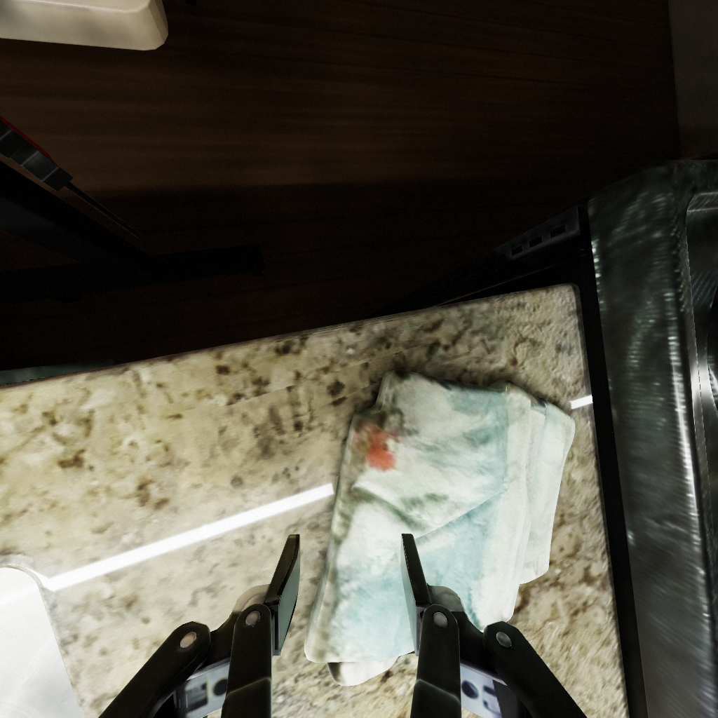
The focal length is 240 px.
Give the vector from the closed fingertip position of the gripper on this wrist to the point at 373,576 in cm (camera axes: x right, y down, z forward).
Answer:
(1.3, 3.2, 1.6)

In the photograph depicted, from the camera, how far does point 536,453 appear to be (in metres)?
0.184

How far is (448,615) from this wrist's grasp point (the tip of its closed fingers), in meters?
0.061

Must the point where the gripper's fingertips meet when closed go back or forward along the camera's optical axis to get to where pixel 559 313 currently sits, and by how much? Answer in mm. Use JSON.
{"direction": "forward", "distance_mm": 74}

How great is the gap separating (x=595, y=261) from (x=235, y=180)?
1152mm

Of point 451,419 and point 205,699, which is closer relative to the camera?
point 205,699

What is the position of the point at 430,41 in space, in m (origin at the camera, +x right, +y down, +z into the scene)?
(0.327, -1.460, 1.094)

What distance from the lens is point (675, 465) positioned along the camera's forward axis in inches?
6.88

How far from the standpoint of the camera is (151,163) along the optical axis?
0.846 m

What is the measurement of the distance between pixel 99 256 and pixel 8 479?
62.6cm

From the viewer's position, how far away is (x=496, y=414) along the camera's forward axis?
16.6 cm

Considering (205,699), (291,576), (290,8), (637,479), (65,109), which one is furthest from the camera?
(290,8)

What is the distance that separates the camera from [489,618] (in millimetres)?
169

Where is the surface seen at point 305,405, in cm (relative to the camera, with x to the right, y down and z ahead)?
(-3.5, 3.0, 15.5)

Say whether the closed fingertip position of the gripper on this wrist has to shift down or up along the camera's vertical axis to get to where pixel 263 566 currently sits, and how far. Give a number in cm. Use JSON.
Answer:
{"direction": "down", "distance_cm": 2.9}

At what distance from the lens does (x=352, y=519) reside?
14.7 cm

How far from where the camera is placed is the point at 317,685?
0.163 meters

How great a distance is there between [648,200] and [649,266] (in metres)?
0.043

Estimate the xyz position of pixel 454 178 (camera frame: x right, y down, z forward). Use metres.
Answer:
(0.460, -0.868, 1.146)

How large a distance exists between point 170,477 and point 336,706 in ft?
0.656

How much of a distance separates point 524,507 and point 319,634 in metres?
0.160

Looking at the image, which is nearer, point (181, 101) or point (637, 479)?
point (637, 479)

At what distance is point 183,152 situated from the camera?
869mm

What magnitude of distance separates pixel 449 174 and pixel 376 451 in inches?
56.18

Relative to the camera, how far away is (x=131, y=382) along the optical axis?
0.131 m

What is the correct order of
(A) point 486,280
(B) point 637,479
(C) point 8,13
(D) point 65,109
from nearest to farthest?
(C) point 8,13, (B) point 637,479, (A) point 486,280, (D) point 65,109

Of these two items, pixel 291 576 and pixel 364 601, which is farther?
pixel 364 601
